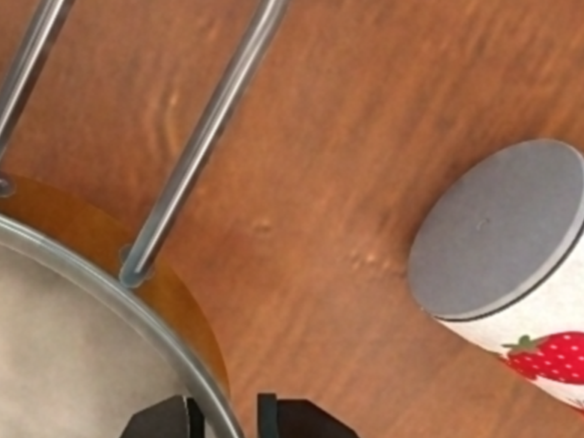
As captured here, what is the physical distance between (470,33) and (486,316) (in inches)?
2.59

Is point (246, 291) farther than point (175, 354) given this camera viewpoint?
Yes

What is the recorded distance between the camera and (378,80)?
13.1 cm

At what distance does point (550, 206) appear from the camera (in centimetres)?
10.8

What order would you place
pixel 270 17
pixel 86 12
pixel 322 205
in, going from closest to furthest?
pixel 270 17 < pixel 86 12 < pixel 322 205

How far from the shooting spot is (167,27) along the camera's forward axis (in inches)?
4.73

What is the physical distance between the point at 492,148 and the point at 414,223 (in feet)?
0.085

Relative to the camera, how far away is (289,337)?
0.492 feet

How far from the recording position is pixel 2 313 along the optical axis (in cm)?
8.6

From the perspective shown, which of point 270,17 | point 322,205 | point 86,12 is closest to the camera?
point 270,17

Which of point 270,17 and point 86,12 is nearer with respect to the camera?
point 270,17

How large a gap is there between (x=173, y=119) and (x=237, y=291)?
49mm

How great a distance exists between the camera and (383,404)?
0.528ft

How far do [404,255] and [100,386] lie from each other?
0.086 meters

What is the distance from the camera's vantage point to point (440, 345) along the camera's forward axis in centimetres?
15.7

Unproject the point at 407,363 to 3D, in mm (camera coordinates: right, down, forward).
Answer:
(32, 42, 157)

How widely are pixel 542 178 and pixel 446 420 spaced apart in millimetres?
86

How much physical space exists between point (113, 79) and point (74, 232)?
6.7cm

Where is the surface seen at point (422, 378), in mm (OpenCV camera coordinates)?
(37, 46, 160)

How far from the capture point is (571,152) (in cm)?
11.2

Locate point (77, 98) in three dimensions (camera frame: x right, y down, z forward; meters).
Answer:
(-0.052, -0.029, 0.122)

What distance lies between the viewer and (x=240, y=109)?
0.421 ft

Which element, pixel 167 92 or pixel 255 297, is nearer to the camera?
pixel 167 92
